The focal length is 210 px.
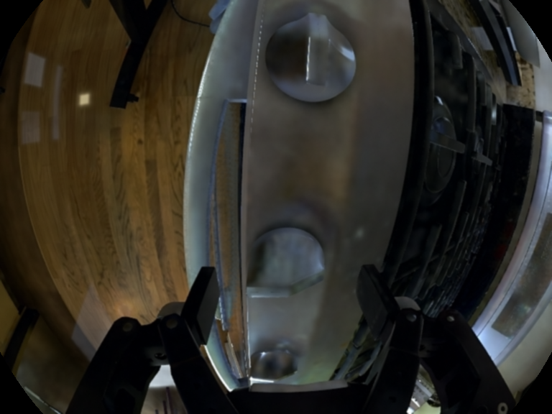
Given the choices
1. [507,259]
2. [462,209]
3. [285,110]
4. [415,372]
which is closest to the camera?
[415,372]

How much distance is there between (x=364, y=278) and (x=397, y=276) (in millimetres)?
93

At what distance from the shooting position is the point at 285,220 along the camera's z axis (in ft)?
0.413

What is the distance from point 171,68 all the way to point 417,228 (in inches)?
40.44

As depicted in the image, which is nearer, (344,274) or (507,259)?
(344,274)

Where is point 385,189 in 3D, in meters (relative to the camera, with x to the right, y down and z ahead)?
(0.071, -0.011, 0.126)

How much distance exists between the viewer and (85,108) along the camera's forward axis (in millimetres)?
615

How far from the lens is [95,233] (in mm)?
808

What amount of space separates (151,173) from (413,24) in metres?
1.011

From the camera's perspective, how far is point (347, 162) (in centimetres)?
11.4

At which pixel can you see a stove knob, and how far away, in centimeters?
(279, 261), 11.2 centimeters

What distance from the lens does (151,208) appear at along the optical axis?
90.2cm

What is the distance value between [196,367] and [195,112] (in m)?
0.156

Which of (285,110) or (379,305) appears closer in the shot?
(379,305)

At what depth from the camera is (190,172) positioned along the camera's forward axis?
0.156m

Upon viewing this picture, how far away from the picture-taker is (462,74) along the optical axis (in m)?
0.179

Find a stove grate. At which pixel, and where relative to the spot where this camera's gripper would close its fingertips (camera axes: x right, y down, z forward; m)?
[402, 238], offset (0.087, -0.014, 0.018)

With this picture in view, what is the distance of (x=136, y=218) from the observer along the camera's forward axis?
88.6 centimetres

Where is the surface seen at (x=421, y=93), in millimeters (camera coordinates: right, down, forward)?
(99, -77, 109)
